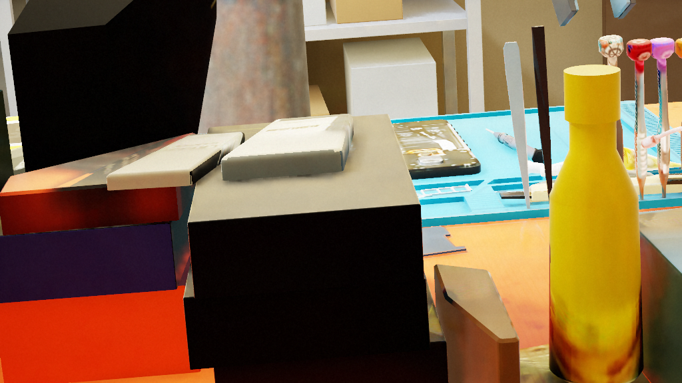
How far back from the lens is the small pack at column 299, row 154?

68.2 cm.

How far back from the lens is pixel column 169, row 34?

77.7 cm.

How far back from the lens is the yellow bottle at column 590, row 169?

63.9 cm.

